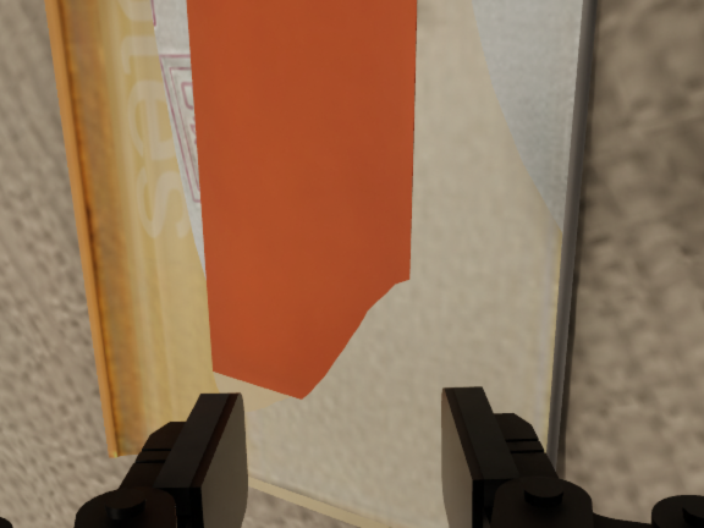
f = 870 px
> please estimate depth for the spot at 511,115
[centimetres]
19.6
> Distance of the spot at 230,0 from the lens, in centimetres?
22.4
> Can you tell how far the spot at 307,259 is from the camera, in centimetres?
23.8
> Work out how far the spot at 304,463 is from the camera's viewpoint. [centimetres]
26.4
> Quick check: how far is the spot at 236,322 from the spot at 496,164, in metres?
0.098
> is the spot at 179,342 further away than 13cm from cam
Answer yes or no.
Yes.
